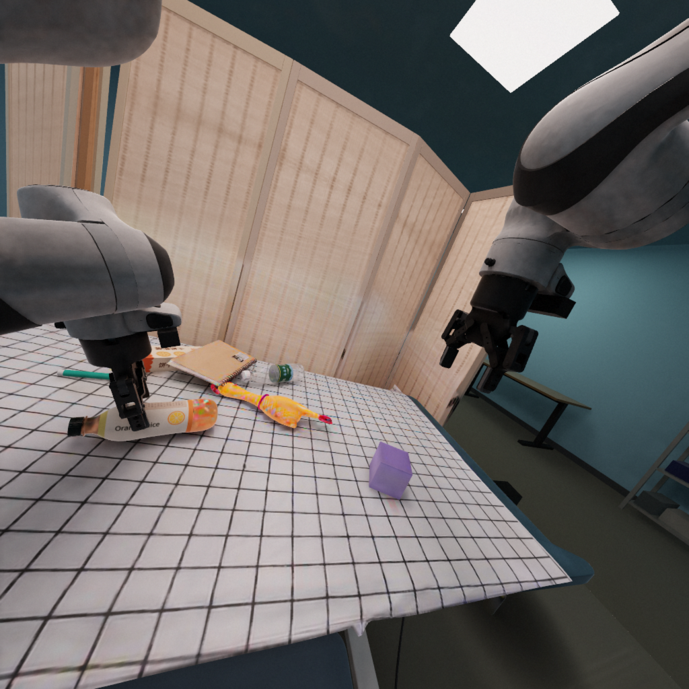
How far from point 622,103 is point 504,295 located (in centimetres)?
18.7

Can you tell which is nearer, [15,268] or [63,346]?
[15,268]

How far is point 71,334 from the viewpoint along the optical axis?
31.0 cm

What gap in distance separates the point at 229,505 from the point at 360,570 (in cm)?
22.5

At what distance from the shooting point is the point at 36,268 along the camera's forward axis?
0.641ft

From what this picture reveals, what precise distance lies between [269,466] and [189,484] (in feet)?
0.444

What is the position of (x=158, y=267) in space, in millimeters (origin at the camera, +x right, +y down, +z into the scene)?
(-212, -88, 265)

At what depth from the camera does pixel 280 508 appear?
0.395m

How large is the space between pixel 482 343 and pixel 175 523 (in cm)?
51.1

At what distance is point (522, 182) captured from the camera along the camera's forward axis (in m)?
0.229

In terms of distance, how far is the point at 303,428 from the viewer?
61.2cm

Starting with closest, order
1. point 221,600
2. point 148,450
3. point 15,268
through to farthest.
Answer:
point 15,268 → point 221,600 → point 148,450

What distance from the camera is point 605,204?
210 millimetres

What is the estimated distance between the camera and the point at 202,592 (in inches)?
10.70

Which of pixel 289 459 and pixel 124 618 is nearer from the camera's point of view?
pixel 124 618

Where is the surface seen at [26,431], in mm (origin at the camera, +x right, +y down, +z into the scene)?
(-508, 139, 370)

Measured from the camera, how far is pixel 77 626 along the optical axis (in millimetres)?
222
